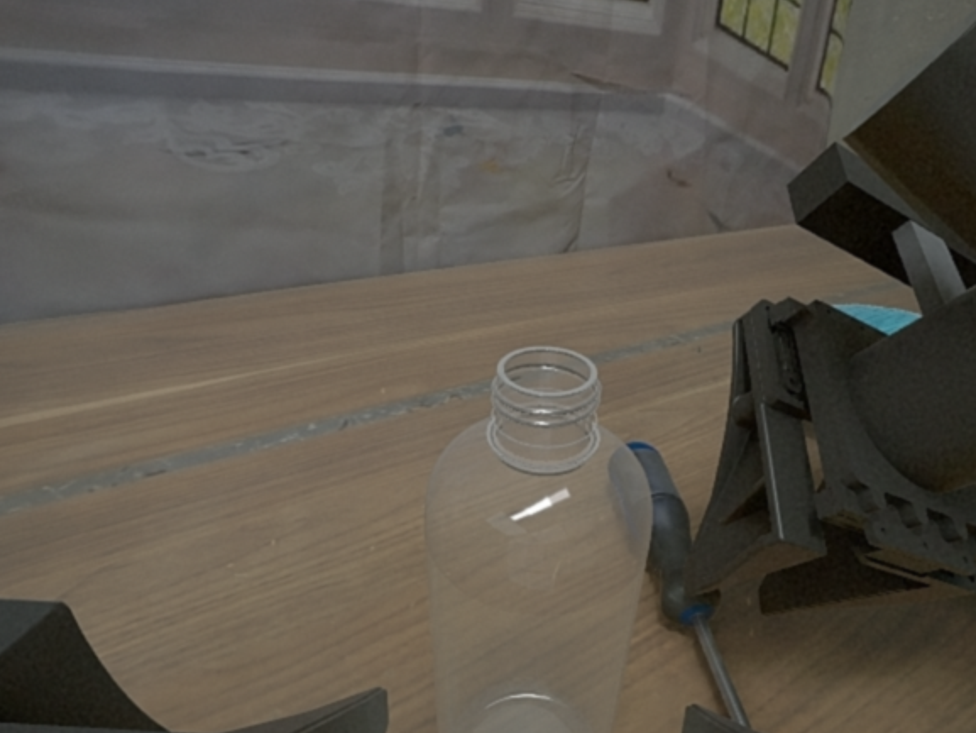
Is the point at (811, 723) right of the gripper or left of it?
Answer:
I'd say right.
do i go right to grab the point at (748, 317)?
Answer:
Yes.
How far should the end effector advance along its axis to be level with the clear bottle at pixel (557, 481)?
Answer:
I'd say 1.3 centimetres.
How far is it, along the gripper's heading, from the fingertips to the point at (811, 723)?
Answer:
Roughly 7.1 centimetres.
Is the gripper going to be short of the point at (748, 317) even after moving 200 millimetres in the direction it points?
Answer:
No.
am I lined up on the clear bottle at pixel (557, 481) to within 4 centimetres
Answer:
No.
